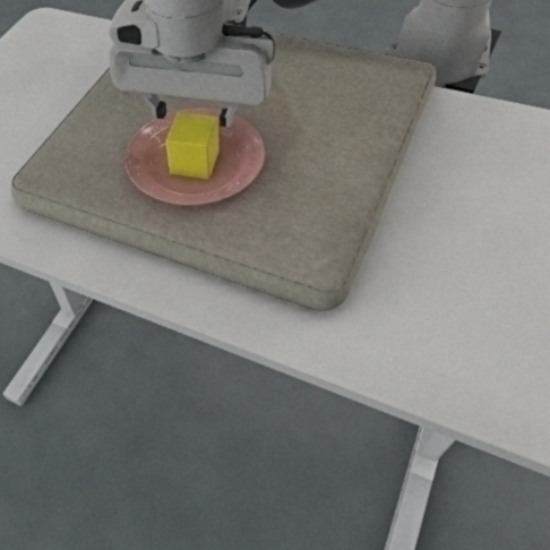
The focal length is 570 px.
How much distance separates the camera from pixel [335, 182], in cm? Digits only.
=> 82.8
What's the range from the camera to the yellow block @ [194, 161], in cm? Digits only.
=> 78.9
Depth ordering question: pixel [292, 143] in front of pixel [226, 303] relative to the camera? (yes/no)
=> no
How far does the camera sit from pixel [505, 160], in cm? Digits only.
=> 94.4
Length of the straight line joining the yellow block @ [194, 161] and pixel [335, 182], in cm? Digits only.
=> 19.9
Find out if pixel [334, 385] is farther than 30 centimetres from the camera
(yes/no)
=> yes
